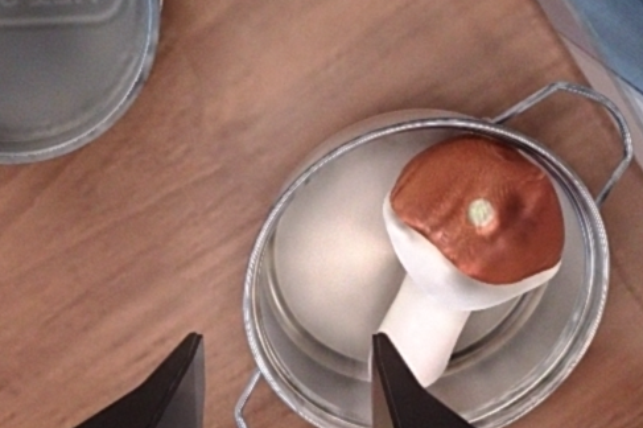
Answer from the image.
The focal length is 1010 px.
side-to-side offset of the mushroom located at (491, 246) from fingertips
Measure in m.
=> 0.047 metres to the right
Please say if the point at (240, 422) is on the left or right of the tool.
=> left
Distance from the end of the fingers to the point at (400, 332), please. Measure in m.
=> ~0.092 metres
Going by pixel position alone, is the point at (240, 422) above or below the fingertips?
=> below
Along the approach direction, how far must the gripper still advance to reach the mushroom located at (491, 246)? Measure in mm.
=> ~52 millimetres
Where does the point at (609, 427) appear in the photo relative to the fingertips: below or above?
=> below
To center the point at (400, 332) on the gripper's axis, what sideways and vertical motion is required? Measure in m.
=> 0.028 metres to the right and 0.024 metres down
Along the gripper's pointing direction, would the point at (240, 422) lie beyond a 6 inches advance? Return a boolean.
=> false
